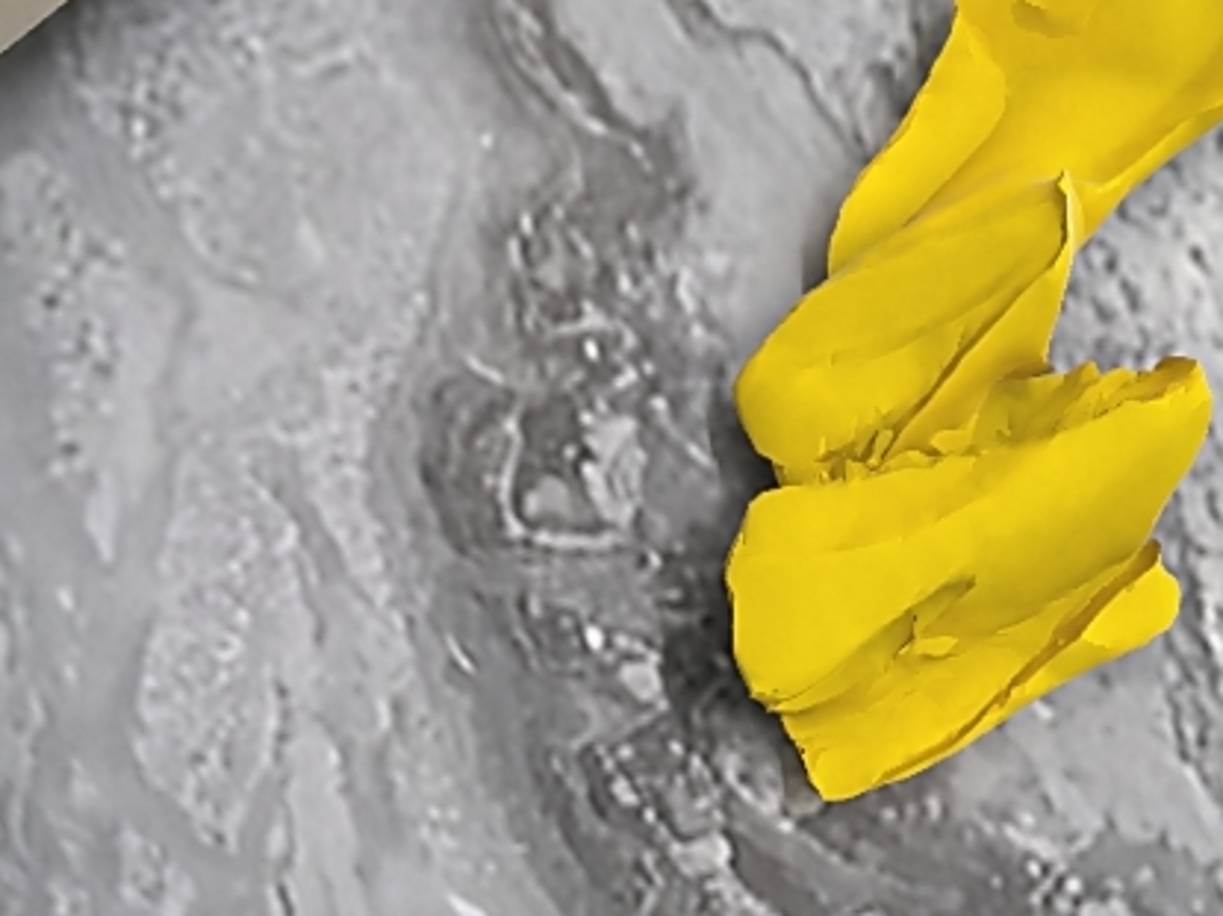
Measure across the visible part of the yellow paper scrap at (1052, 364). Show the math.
True span ≈ 4.2 cm
Edge pixels: (787, 314), (1213, 395)
Span in pixels = √((1213 − 787)² + (395 − 314)²) = 434 px
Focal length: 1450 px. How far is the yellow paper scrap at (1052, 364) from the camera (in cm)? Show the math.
Depth = focal length × true span ÷ span in pixels = 1450 × 4.2 ÷ 434 = 14.0 cm
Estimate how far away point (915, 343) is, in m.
0.138
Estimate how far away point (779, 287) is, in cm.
15.4
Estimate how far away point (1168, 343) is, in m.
0.149
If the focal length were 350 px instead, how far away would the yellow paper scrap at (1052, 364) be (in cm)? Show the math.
Depth = focal length × true span ÷ span in pixels = 350 × 4.2 ÷ 434 = 3.4 cm
